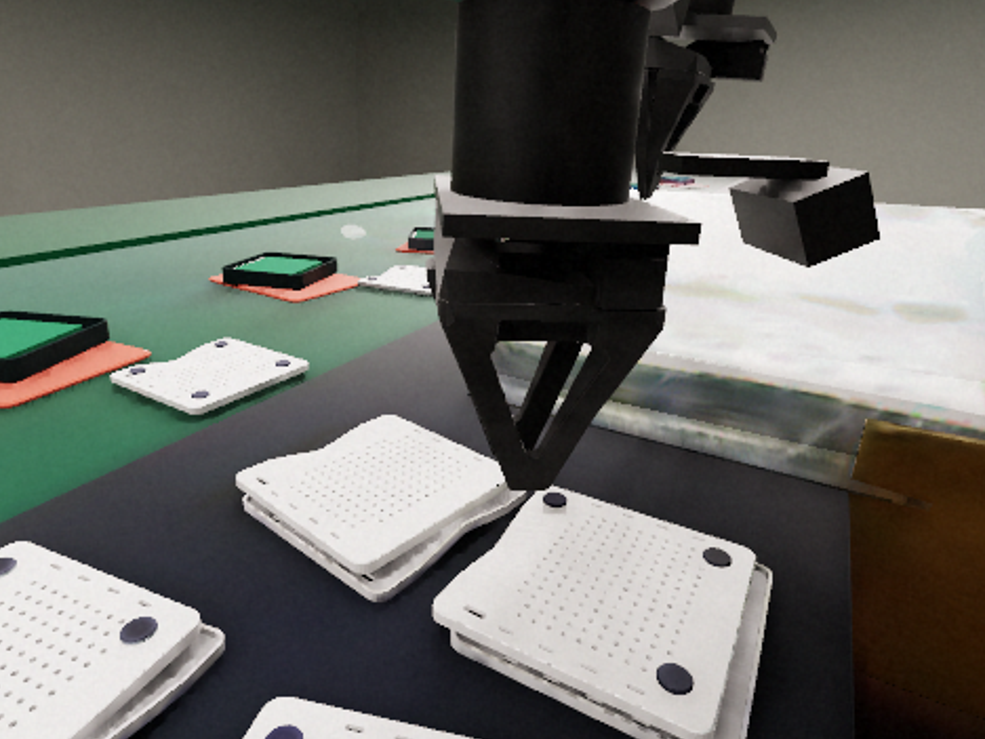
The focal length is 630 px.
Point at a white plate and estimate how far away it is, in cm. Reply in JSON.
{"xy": [548, 575], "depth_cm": 25.1}
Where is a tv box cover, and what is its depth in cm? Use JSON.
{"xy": [179, 676], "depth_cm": 21.2}
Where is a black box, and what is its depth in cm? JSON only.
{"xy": [22, 358], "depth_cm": 45.4}
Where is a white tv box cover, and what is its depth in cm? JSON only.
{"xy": [400, 497], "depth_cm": 30.0}
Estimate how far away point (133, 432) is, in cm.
40.1
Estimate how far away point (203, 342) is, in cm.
56.3
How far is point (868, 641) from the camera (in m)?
0.385
